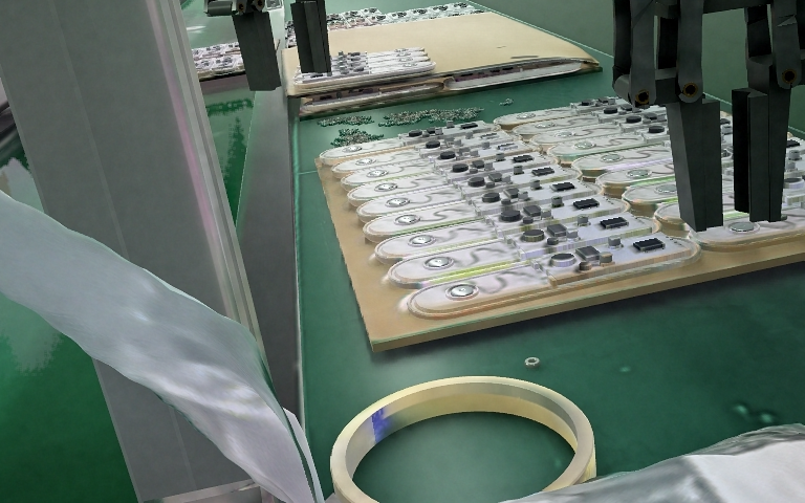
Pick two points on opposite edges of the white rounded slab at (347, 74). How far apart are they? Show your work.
Actual span ≈ 14.3 cm
Edges: (293, 82), (434, 62)
Apparent span = √((434 - 293)² + (82 - 62)²) = 142 px
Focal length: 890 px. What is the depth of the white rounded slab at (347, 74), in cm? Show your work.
Distance = focal length · actual span / apparent span = 890 · 14.3 / 142 = 89.6 cm
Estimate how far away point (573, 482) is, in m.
0.27
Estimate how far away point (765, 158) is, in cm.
38.1
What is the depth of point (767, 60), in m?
0.38
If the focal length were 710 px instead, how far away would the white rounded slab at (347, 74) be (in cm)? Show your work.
Distance = focal length · actual span / apparent span = 710 · 14.3 / 142 = 71.5 cm
